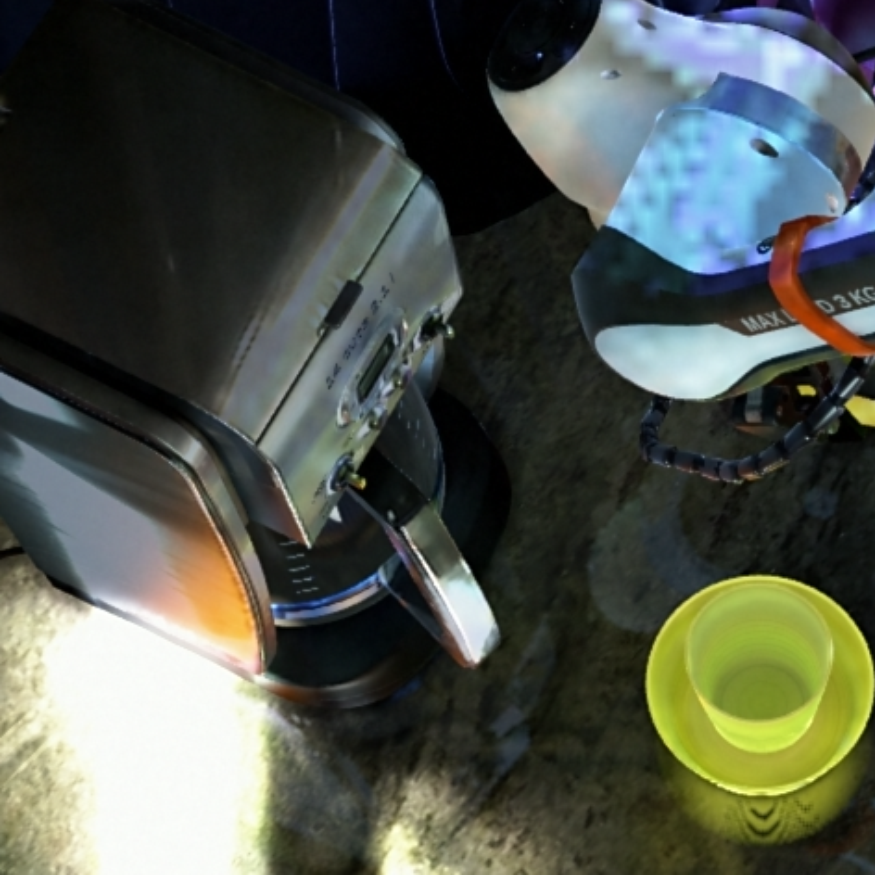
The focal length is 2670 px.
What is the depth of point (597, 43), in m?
1.218
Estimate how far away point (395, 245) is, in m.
1.216
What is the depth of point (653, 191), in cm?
119.3
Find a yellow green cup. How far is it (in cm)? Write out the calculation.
Pixel: (764, 646)
Opposite edges: (728, 743), (781, 585)
Apparent size = sqrt((781 - 728)^2 + (743 - 585)^2) = 167 px
Actual size: about 9.2 cm
Distance from the camera = focal length * actual size / apparent size = 2670 * 9.2 / 167 = 147.1 cm
